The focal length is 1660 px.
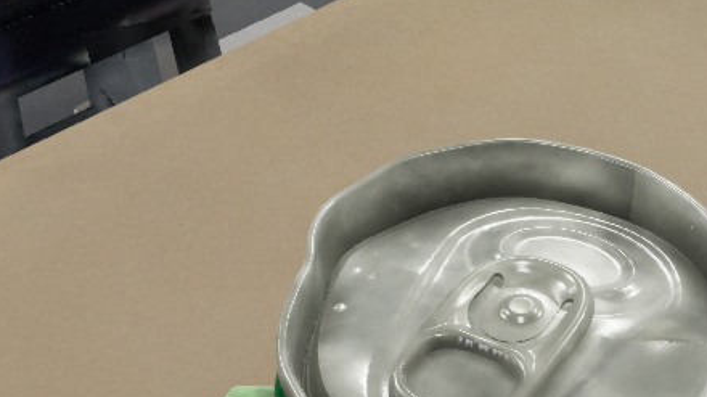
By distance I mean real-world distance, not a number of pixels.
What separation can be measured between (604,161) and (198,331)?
0.222 meters

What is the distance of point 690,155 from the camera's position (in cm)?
43.2

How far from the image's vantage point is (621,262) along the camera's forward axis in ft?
0.551

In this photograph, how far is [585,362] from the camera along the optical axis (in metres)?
0.156

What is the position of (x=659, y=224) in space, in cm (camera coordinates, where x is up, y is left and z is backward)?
(-0.3, -3.3, -17.6)

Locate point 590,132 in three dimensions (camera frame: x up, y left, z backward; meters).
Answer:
(0.018, -0.064, -0.443)

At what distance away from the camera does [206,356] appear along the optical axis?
38.2 cm

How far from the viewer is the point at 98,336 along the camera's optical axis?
1.279 feet

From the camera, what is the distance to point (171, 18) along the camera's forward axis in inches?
59.32

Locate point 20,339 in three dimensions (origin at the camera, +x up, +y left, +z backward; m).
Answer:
(-0.032, 0.076, -0.391)

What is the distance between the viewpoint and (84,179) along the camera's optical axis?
43.9 centimetres

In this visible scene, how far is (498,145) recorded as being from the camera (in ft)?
0.591

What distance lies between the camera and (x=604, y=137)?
1.447 ft
